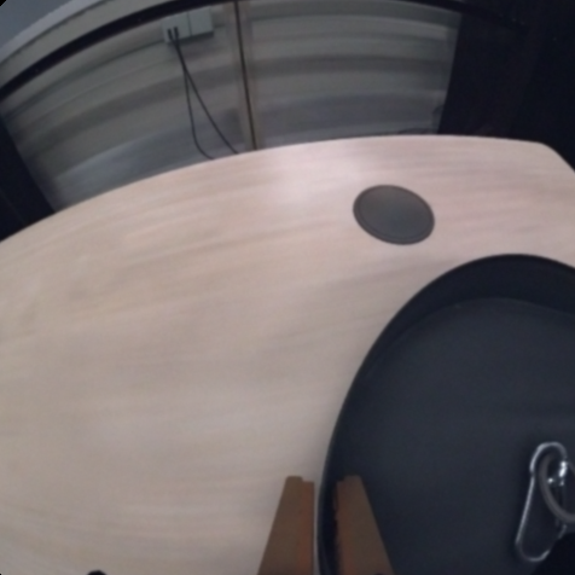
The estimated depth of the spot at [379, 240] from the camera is 5.9 in.
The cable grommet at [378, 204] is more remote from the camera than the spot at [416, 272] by 0.9 in.
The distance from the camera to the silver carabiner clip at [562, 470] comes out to 2.1 in.
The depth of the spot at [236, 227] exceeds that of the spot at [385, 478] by 3.5 in.
